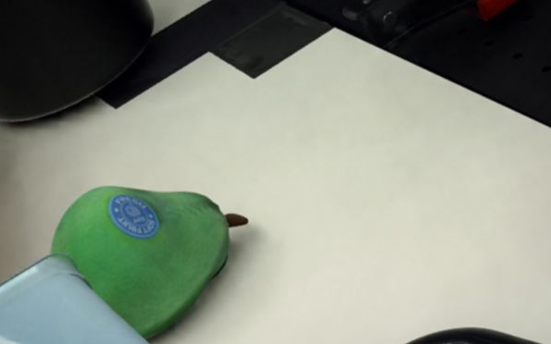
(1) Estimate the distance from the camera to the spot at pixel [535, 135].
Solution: That's 3.7 feet.
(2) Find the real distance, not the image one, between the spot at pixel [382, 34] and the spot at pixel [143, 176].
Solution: That's roughly 0.5 feet.
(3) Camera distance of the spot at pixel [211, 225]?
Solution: Somewhere near 3.7 feet.
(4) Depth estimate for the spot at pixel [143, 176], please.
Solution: About 4.1 feet.
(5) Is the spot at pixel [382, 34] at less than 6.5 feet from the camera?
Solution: yes
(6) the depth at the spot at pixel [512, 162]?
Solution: Its depth is about 3.7 feet.
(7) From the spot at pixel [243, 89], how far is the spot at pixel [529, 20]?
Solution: Somewhere around 0.5 feet.
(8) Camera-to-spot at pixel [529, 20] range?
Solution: Its depth is about 4.3 feet.
